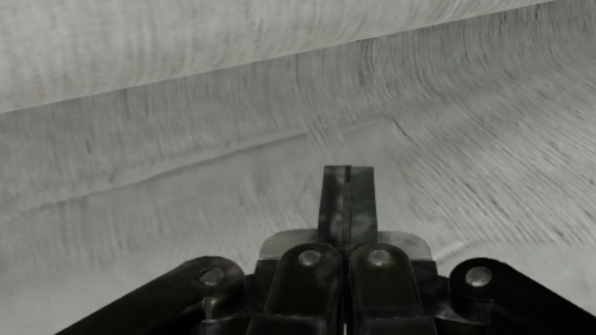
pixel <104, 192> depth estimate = 12.3 inches
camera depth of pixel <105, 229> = 11.8 inches
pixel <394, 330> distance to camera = 4.3 inches
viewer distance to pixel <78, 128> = 12.5 inches
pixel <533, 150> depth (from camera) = 13.7 inches
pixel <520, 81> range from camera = 15.8 inches
